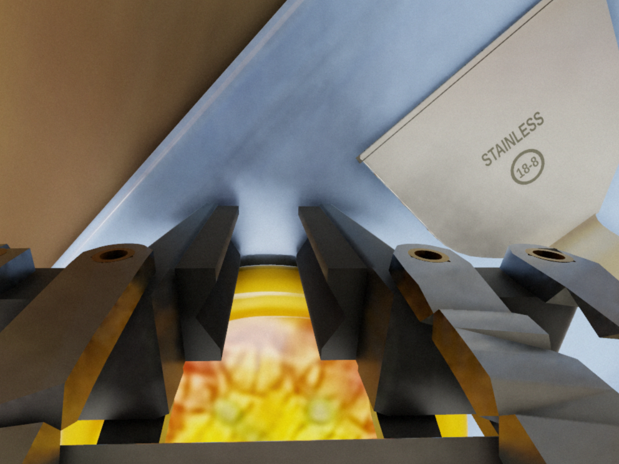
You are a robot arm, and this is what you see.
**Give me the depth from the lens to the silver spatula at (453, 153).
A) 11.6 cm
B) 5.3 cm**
A

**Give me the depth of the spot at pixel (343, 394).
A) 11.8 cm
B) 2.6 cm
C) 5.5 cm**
A

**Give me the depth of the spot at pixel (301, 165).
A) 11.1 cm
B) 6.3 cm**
A

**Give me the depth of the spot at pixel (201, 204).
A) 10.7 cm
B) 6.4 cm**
A

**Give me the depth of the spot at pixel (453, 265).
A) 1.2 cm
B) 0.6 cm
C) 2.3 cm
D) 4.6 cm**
D

